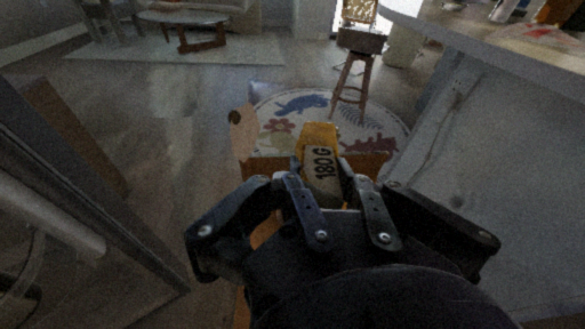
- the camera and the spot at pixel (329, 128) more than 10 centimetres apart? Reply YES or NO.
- YES
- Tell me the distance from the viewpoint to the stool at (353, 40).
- about 142.1 centimetres
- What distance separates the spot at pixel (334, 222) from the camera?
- about 9.6 centimetres
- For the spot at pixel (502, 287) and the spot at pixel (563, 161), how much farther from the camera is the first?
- about 11.8 centimetres
